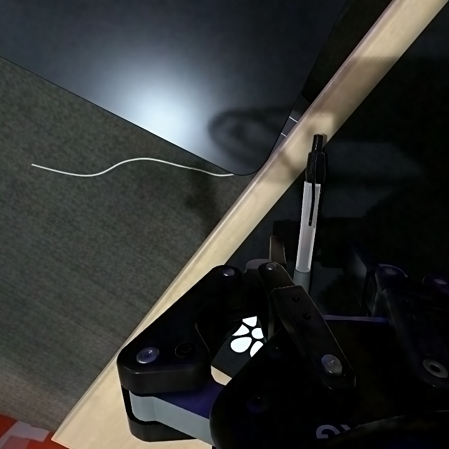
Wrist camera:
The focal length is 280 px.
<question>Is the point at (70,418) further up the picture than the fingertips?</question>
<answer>No.</answer>
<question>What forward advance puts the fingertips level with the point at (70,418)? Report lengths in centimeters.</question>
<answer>Approximately 2.3 centimeters.</answer>
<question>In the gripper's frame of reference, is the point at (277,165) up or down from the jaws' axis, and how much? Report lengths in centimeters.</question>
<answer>Up 4.9 centimeters.</answer>
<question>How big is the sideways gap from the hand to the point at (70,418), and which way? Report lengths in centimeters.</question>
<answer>Left 21.0 centimeters.</answer>
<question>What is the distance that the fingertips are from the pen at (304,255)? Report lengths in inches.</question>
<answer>Approximately 0.5 inches.</answer>
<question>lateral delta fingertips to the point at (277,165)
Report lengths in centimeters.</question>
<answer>Left 2.1 centimeters.</answer>
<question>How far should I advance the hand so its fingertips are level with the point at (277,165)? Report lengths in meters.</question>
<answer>Approximately 0.024 meters.</answer>
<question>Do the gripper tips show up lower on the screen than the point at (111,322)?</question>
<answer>No.</answer>
